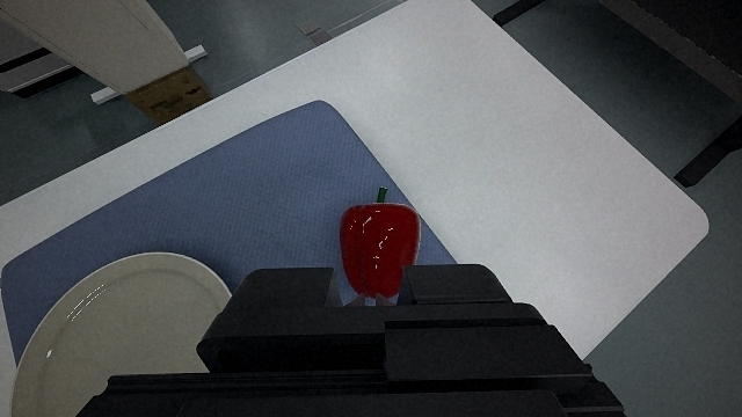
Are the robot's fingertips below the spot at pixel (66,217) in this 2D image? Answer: yes
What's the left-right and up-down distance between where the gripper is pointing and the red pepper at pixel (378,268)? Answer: right 0.7 centimeters, up 0.1 centimeters
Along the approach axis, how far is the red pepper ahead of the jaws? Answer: 2.9 centimeters
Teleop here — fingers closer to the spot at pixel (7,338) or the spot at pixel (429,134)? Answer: the spot at pixel (429,134)
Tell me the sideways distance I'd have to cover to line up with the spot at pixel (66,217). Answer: left 40.4 centimeters
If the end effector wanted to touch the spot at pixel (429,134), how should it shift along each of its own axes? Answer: right 9.3 centimeters, up 6.4 centimeters, forward 24.4 centimeters
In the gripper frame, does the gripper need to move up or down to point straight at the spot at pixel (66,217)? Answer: down
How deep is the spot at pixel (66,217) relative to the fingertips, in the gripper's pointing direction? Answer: 15.9 centimeters
